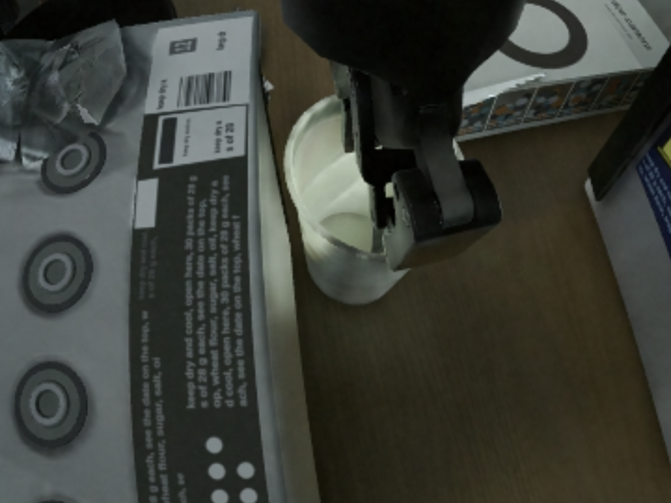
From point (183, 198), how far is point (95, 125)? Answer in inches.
1.7 inches
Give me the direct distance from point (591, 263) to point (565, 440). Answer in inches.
5.1 inches
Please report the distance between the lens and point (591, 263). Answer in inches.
14.1 inches
